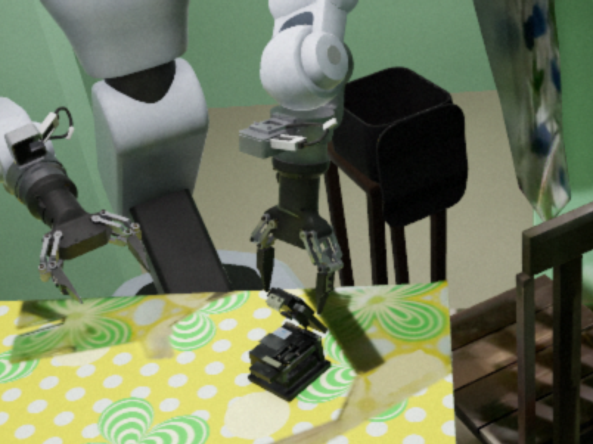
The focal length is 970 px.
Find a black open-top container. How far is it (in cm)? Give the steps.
Pixel: (396, 152)
Edge pixels: (361, 78), (452, 206)
Apparent span = √((452 - 361)² + (206 - 78)²) = 157 px
True span ≈ 27.9 cm
Depth = focal length · true span / apparent span = 970 · 27.9 / 157 = 172.4 cm
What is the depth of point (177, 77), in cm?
161.9
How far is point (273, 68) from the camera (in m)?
1.079
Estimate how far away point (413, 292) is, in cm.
138.3
